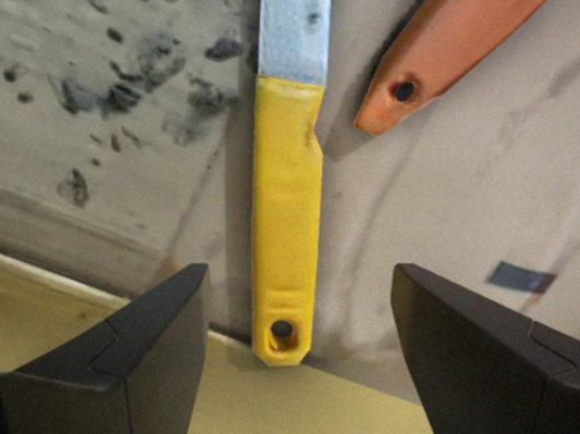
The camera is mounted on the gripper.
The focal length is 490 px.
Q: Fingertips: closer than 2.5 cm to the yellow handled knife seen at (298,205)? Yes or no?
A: no
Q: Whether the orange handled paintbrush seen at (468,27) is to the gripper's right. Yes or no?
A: yes
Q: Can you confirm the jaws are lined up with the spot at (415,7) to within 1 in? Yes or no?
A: no
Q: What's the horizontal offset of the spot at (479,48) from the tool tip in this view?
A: right: 2.1 in
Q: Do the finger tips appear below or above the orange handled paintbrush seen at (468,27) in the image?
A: below
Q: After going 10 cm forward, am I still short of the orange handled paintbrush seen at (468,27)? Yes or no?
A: no
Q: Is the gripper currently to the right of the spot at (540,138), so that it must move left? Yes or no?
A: no
